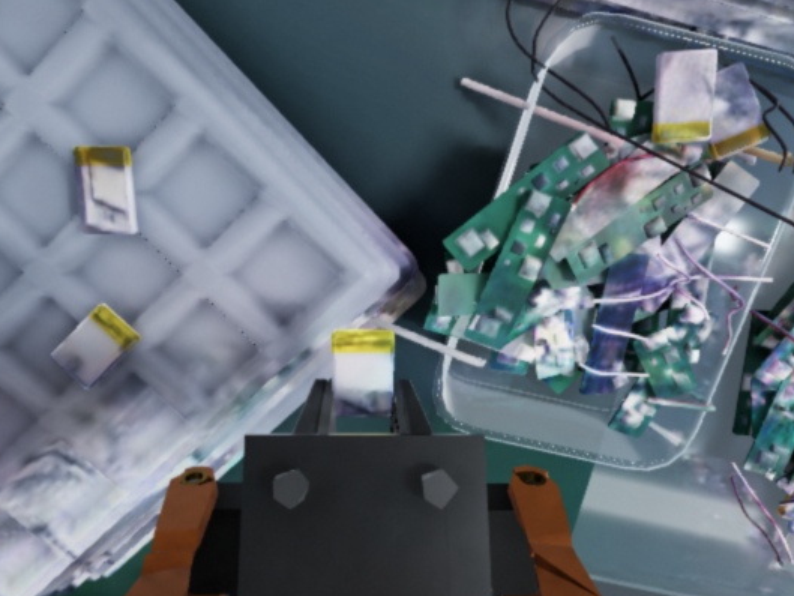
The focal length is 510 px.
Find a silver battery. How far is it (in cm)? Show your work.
Pixel: (114, 195)
Endpoints: (100, 145), (109, 234)
Size in pixels = √((109 - 100)² + (234 - 145)²) = 89 px
Real size ≈ 3.3 cm
Distance from the camera = focal length × real size / size in pixels = 510 × 3.3 / 89 = 18.9 cm
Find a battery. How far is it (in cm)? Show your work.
Pixel: (350, 352)
Endpoints: (331, 373), (393, 373)
Size in pixels = 393 - 331 = 62 px
Real size ≈ 2.1 cm
Distance from the camera = focal length × real size / size in pixels = 510 × 2.1 / 62 = 17.3 cm
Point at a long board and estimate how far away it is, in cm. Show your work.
Pixel: (532, 233)
Endpoints: (483, 345), (551, 195)
Size in pixels = √((551 - 483)² + (345 - 195)²) = 165 px
Real size ≈ 6.6 cm
Distance from the camera = focal length × real size / size in pixels = 510 × 6.6 / 165 = 20.4 cm
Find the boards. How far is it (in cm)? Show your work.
Pixel: (665, 254)
Endpoints: (545, 382), (732, 63)
Size in pixels = √((732 - 545)² + (382 - 63)²) = 370 px
Real size ≈ 14.8 cm
Distance from the camera = focal length × real size / size in pixels = 510 × 14.8 / 370 = 20.4 cm
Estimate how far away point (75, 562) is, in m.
0.250
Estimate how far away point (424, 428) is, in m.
0.149
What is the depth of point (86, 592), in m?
1.108
